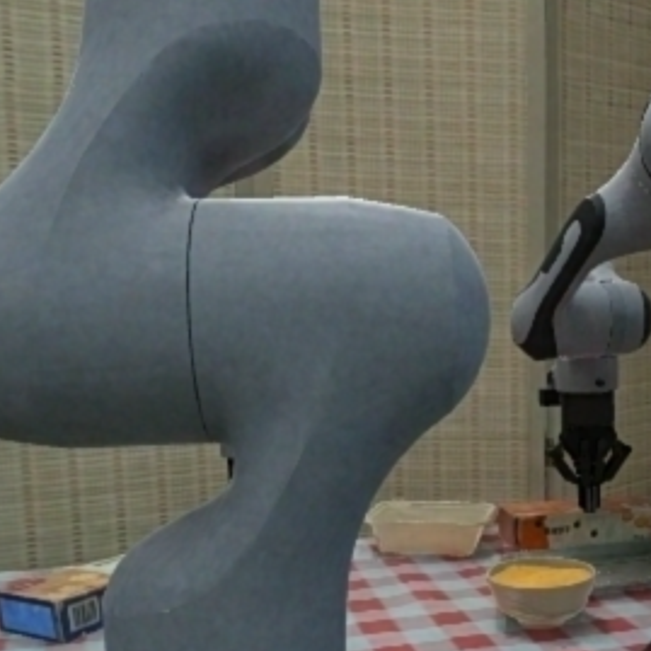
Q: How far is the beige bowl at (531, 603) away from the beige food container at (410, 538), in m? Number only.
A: 0.364
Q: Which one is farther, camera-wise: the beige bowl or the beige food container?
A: beige food container
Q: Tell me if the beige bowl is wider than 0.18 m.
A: no
